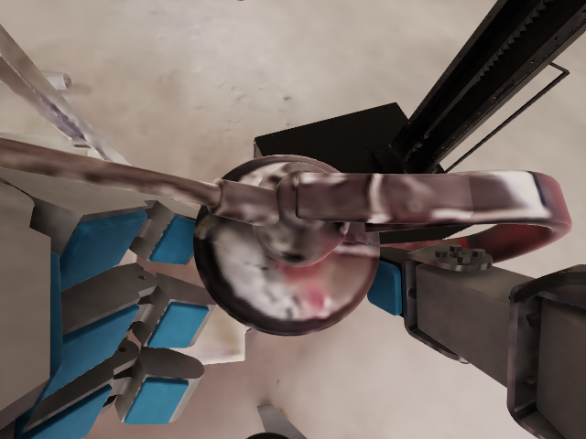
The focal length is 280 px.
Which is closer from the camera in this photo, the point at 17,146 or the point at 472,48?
the point at 17,146

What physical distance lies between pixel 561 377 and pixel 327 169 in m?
0.098

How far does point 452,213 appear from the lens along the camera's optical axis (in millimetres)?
76

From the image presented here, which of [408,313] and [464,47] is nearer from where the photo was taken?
[408,313]

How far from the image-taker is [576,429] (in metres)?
0.062

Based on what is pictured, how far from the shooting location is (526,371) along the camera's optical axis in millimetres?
74

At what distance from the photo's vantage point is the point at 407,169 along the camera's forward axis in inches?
32.99

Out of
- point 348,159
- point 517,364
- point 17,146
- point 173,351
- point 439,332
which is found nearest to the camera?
point 17,146

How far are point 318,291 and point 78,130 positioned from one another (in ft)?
2.294

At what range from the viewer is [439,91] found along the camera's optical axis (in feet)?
2.183

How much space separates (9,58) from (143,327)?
1.753ft

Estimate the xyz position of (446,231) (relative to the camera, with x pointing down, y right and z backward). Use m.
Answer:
(0.038, 0.466, -0.838)

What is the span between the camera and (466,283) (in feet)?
0.280

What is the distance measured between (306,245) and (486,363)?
6.4 centimetres

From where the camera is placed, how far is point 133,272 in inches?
4.58

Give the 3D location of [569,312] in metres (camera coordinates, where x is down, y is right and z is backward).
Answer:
(0.021, 0.061, -0.061)

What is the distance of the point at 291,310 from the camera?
100mm

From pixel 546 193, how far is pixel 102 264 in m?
0.134

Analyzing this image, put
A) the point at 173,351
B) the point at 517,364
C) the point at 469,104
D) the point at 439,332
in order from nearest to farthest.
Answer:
the point at 517,364 → the point at 439,332 → the point at 173,351 → the point at 469,104

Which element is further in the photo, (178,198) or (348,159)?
(348,159)

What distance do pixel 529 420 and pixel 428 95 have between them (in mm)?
761

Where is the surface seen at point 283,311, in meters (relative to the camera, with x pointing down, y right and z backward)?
(0.033, -0.003, -0.100)

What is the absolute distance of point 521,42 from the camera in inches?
20.21
